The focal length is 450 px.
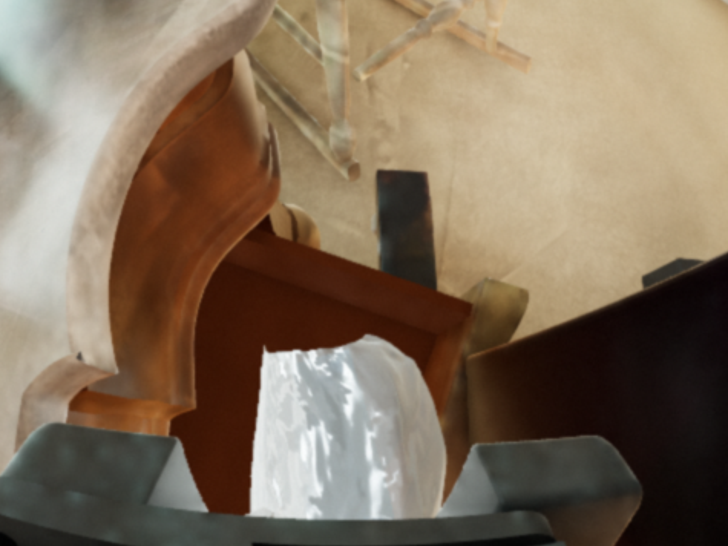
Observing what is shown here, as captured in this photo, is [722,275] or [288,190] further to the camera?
[288,190]

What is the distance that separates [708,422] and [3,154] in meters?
0.199

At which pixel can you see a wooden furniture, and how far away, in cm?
(334, 146), 61.9 cm

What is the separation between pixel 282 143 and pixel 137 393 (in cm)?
64.5

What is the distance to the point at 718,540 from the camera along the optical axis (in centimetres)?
6.5

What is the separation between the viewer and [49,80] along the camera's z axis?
0.368 feet

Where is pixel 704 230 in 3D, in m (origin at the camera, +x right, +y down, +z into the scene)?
(0.736, -0.100, 0.791)

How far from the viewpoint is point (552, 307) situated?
70.0cm

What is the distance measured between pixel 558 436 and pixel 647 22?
1354 millimetres

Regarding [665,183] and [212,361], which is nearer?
[212,361]

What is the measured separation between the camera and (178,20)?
122mm

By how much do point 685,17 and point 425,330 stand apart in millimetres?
1481

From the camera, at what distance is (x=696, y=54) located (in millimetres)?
979

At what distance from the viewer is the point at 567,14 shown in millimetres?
928

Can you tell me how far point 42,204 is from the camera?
0.100m

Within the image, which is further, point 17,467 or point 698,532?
point 698,532

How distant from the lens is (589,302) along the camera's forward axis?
710 millimetres

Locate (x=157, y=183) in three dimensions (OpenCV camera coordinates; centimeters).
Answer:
(-7.4, -3.3, 15.1)
